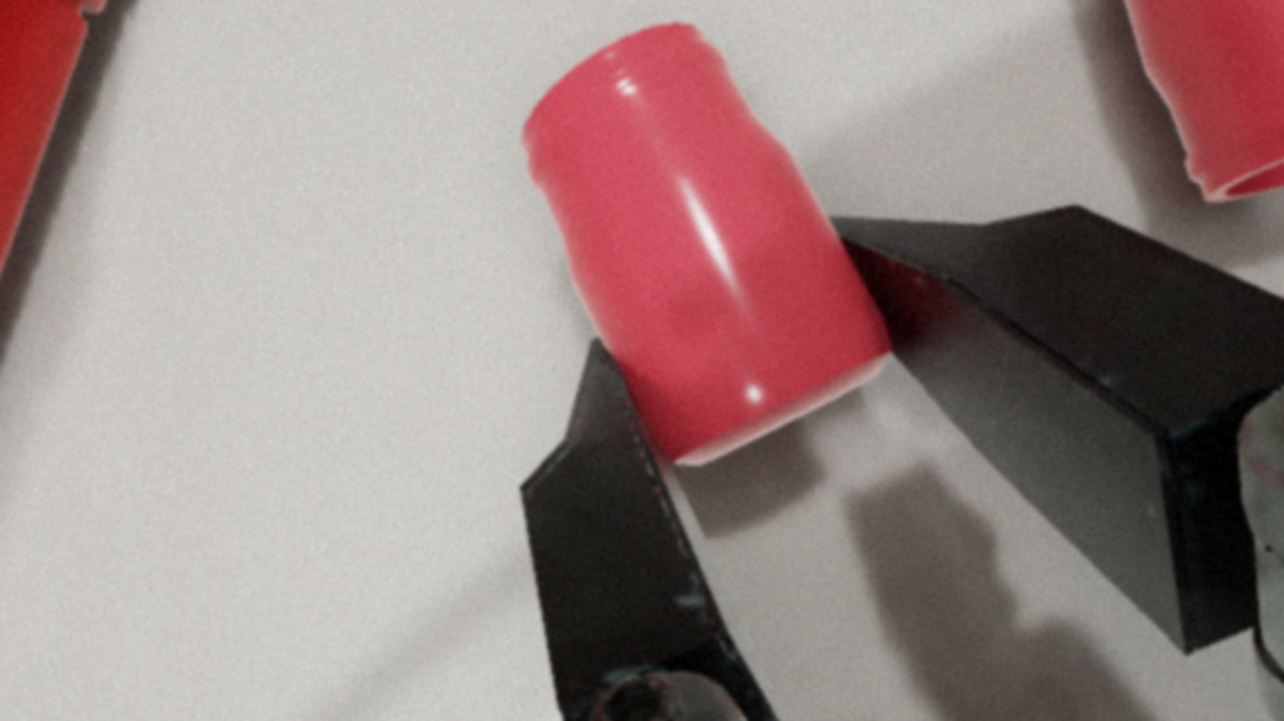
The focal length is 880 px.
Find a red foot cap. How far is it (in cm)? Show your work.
Location: (683, 261)
Endpoints: (592, 55), (792, 420)
Size in the image = √((792 − 592)² + (420 − 55)²) = 416 px
Real size ≈ 4.2 cm
Depth = focal length × real size / size in the image = 880 × 4.2 / 416 = 8.9 cm
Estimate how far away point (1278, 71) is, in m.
0.09
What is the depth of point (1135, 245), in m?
0.06
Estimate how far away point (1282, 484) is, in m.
0.04
